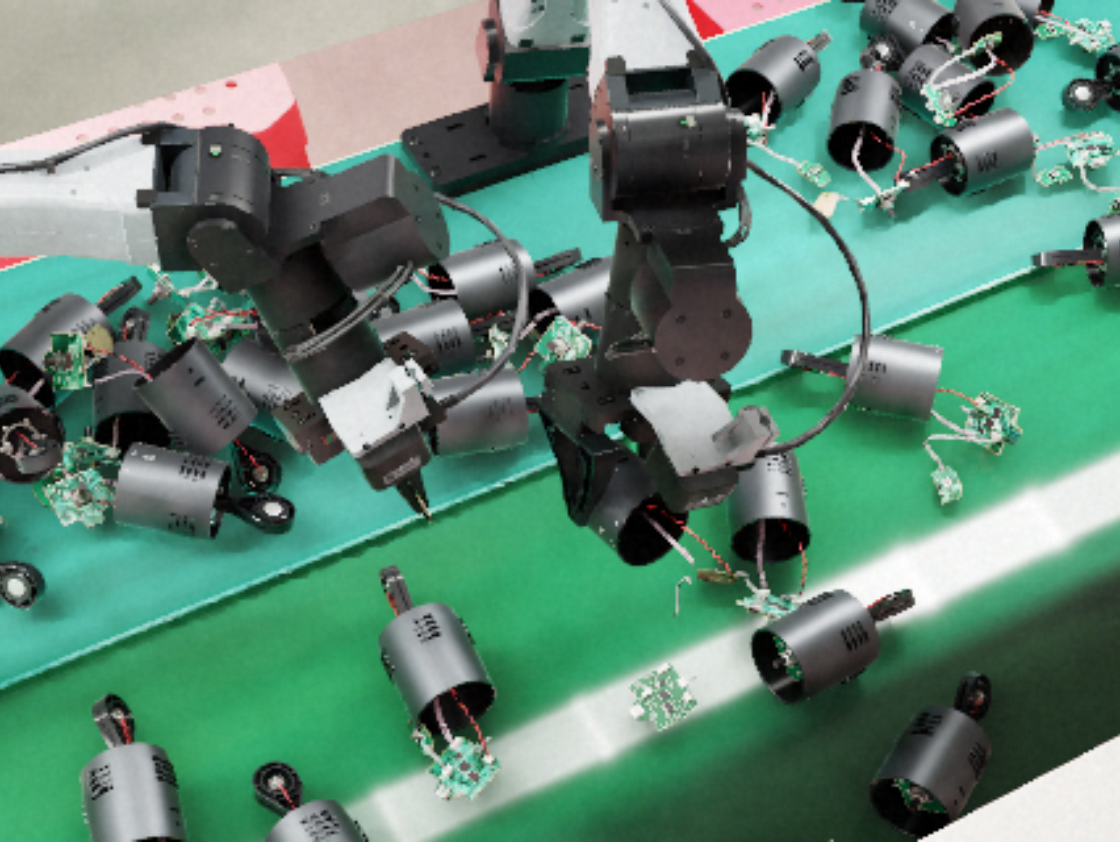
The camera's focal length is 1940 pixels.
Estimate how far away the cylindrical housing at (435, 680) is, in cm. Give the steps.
Real size ≈ 5.5 cm
Edge pixels: (399, 695), (481, 663)
Size in the image = √((481 - 399)² + (695 - 663)²) = 88 px
Distance from the camera = focal length · real size / size in the image = 1940 · 5.5 / 88 = 121.2 cm
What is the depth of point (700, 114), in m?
1.09
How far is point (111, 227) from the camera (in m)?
1.11
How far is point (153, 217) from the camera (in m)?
1.10
